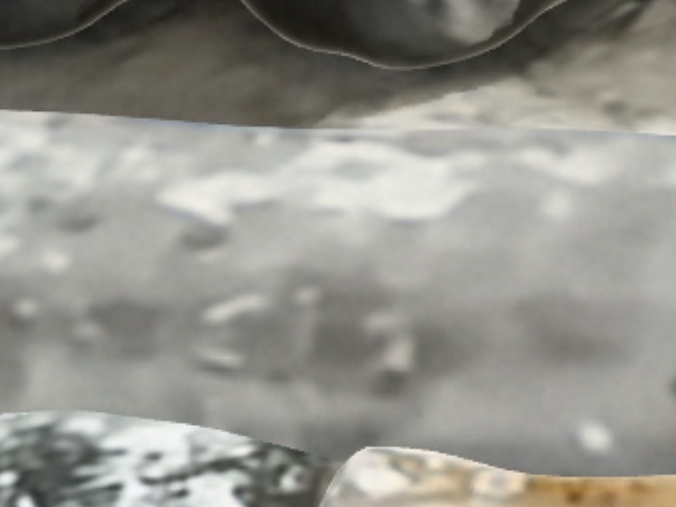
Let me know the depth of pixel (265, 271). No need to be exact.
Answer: It's about 33 centimetres away.
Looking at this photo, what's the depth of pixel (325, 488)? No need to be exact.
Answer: Close to 30 centimetres.
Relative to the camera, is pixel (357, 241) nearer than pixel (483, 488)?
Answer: no
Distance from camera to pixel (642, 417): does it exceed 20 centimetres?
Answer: yes
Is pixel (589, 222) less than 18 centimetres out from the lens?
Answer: no
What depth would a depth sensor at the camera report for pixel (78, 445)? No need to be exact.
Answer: Around 31 centimetres.
